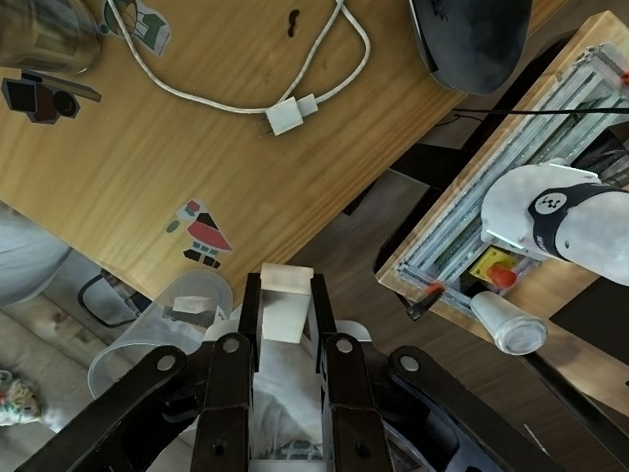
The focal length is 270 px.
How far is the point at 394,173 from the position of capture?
1.273 meters

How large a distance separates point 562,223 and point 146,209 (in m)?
0.570

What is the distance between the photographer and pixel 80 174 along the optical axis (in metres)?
0.261

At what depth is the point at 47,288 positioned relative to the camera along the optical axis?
0.958m

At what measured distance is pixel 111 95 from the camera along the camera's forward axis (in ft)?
0.781

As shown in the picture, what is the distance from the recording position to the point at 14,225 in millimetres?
539

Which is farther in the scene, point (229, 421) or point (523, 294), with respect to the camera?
point (523, 294)

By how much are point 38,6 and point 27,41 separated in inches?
0.94

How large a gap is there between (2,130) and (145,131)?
0.498ft

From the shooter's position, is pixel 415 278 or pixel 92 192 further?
pixel 415 278

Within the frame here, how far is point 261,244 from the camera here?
1.048 ft

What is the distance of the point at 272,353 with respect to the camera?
1.256 meters

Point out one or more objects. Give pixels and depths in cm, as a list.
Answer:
- white charging cable [309, 101]: 24.6 cm
- white lidded container [509, 324]: 55.9 cm
- cream wooden block [289, 291]: 11.6 cm
- white power adapter [287, 114]: 24.4 cm

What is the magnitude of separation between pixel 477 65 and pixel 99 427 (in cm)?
29.5

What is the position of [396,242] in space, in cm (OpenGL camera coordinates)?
(20.3, -1.9, -73.3)

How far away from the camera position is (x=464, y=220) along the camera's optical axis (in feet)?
1.935

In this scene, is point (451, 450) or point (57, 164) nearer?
point (451, 450)

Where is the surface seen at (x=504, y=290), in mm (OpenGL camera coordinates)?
(418, -125, -671)
